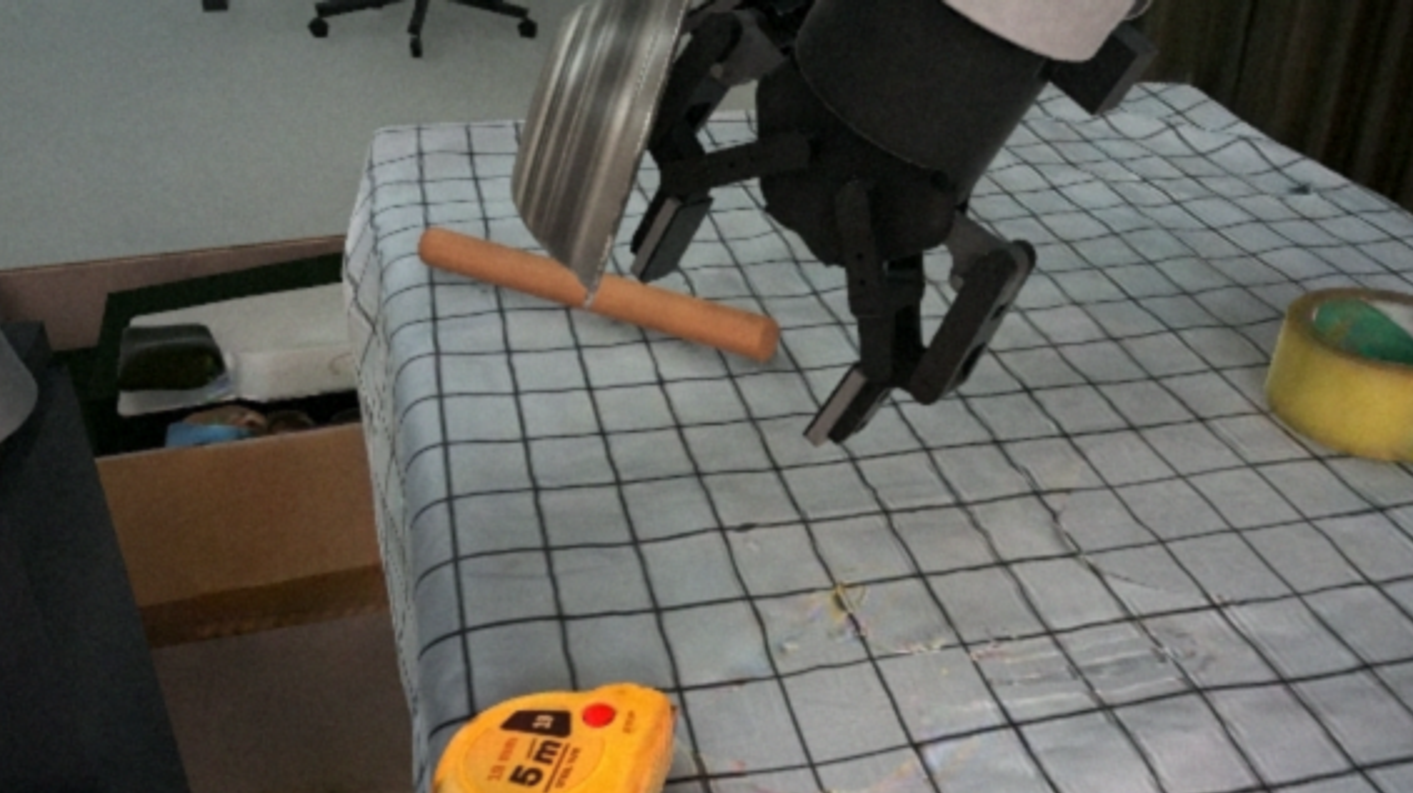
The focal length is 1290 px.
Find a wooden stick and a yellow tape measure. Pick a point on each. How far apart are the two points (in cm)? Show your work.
Wooden stick: at (553, 276), depth ≈ 74.6 cm
Yellow tape measure: at (543, 766), depth ≈ 39.8 cm
Offset in the image plane ≈ 20.7 cm
Depth offset = 74.6 - 39.8 = 34.8 cm
Straight-line distance = √(offset in the image plane² + depth offset²) = √(20.7² + 34.8²) = 40.5 cm
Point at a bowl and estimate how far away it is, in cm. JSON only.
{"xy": [566, 216], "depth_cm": 45.8}
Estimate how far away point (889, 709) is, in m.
0.480
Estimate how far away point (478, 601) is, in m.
0.516
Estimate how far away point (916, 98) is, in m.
0.378
